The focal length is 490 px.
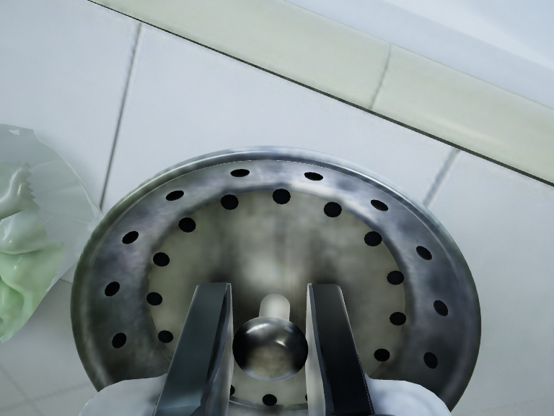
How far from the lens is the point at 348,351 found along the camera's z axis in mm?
80

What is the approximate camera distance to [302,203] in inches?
3.75

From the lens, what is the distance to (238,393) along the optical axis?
11.7 cm

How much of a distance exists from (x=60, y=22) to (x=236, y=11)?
5.7 centimetres

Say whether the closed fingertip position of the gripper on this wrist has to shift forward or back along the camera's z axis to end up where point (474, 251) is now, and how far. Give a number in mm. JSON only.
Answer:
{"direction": "forward", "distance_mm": 70}

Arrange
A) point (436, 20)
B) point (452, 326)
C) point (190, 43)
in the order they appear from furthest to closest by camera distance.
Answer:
point (436, 20) → point (190, 43) → point (452, 326)

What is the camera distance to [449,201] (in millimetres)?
168

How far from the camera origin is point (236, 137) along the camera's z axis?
16.7 cm

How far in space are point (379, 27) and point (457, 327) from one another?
11.1 centimetres

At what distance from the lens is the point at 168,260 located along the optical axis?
0.102 metres

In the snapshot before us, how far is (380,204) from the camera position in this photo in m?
0.087

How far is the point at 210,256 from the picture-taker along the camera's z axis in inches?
4.02

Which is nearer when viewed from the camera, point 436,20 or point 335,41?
point 335,41

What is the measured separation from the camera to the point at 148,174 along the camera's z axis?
0.177m

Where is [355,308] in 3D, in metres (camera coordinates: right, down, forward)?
(0.017, 0.021, 0.105)

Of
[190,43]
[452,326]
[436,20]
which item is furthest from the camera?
[436,20]

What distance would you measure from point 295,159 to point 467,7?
20.7 cm

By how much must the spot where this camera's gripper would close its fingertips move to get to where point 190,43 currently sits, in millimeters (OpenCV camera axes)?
(-26, -76, 51)

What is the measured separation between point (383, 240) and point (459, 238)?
8.7 centimetres

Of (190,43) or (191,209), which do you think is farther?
(190,43)

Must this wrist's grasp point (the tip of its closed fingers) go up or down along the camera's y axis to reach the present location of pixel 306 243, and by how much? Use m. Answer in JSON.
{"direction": "up", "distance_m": 0.017}

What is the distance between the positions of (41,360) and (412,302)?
18.9 centimetres

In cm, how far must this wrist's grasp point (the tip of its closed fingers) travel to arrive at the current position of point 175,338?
2.3

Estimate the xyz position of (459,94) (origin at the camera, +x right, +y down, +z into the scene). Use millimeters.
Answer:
(58, -36, 157)

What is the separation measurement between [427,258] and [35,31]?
0.143 m

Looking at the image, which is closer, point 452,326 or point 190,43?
point 452,326

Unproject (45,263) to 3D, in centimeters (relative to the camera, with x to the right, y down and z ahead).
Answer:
(-8.2, 2.0, 17.5)
